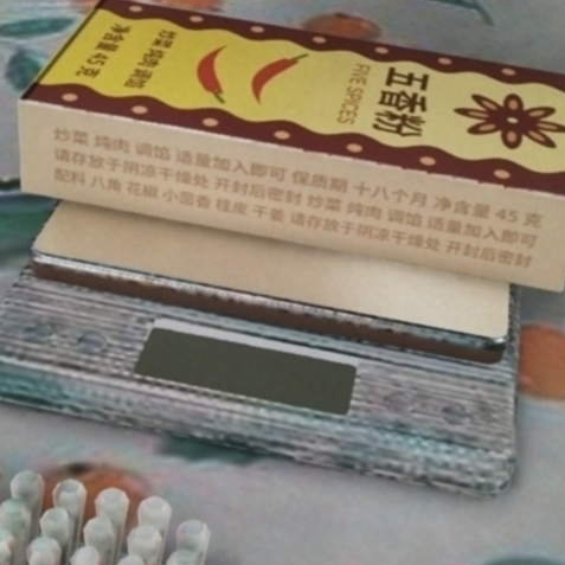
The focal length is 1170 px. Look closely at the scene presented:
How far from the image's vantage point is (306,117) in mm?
245

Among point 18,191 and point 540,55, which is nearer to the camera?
point 18,191

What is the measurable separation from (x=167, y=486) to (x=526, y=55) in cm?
21.6

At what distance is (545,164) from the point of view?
239 millimetres

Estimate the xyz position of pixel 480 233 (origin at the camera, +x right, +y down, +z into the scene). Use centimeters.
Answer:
(4.0, -1.0, 23.7)

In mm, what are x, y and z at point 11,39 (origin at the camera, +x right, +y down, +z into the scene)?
(-82, -73, 348)

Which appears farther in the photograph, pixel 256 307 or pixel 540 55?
pixel 540 55

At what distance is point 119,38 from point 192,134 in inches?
1.73

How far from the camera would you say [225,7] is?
1.242 feet

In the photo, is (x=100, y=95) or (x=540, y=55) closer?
(x=100, y=95)

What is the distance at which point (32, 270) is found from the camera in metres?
0.243

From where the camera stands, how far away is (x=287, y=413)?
0.216 meters

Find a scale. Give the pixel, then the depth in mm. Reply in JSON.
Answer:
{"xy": [228, 296], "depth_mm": 233}

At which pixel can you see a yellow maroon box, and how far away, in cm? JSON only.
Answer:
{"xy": [167, 100], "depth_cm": 24.5}

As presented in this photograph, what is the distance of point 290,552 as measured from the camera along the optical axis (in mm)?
202

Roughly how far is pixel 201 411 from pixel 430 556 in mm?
48

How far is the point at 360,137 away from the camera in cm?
24.0

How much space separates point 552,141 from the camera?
24.7 cm
